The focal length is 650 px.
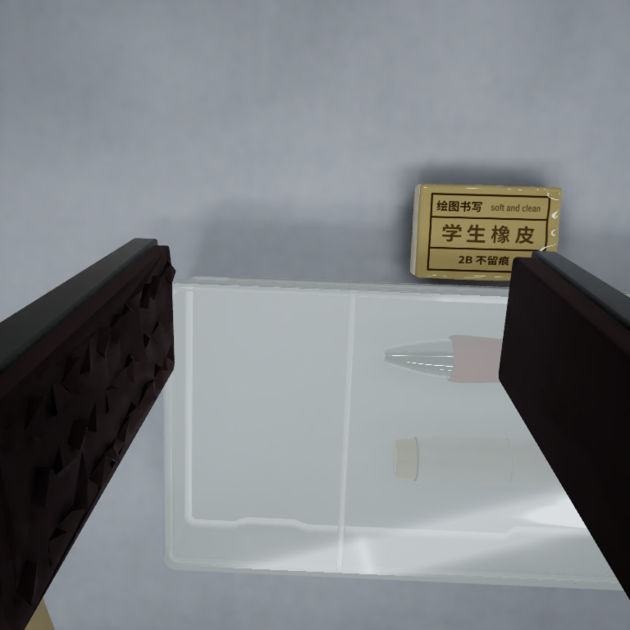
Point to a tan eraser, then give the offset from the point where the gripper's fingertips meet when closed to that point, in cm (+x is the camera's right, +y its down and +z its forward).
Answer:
(472, 221), offset (3.3, -2.2, 5.5)

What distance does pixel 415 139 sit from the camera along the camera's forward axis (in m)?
0.16

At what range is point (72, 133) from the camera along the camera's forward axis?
16.2 centimetres

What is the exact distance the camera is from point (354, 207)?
16.4cm

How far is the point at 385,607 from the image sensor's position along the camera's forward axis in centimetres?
18.3

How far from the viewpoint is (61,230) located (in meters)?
0.17

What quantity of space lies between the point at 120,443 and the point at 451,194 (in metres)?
0.10

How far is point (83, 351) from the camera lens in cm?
6.1

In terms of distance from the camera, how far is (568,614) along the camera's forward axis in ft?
0.60

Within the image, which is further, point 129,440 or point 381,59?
point 381,59

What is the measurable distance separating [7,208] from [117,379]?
115 millimetres

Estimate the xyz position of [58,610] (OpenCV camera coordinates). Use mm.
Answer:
(-73, 84, 185)

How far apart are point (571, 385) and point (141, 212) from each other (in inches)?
4.84

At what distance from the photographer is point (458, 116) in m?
0.16

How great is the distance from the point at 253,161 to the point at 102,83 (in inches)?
1.61

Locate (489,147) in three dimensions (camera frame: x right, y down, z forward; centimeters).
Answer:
(4.3, -4.1, 16.0)

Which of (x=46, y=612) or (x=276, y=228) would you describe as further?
(x=46, y=612)

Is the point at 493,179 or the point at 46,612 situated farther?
the point at 46,612
